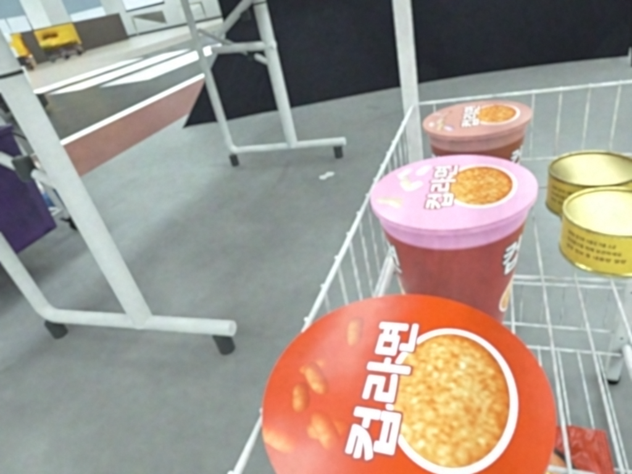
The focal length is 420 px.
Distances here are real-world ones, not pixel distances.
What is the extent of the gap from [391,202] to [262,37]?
1.270 metres

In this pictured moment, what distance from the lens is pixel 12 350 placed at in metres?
0.937

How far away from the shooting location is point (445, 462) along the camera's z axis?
5.07 inches

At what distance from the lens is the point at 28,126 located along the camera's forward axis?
0.610 m

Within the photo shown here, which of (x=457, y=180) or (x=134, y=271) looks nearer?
(x=457, y=180)

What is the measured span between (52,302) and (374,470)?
3.857 ft

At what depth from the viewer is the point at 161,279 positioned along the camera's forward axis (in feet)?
3.498

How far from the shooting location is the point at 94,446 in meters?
0.679

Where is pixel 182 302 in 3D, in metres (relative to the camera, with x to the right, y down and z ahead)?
(-0.305, 0.151, 0.965)

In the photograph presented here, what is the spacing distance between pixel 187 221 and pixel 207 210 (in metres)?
0.075

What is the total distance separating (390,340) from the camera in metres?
0.174

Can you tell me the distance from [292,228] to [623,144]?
0.968 meters

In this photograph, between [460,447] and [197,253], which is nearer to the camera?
[460,447]

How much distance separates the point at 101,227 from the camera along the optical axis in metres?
0.715

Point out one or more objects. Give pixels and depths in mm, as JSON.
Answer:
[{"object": "white wire rack", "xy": [416, 148], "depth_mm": 500}]

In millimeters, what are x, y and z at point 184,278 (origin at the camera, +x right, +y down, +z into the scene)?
(-327, 104, 1050)

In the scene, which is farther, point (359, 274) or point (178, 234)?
point (178, 234)

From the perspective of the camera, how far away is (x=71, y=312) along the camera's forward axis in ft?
2.909
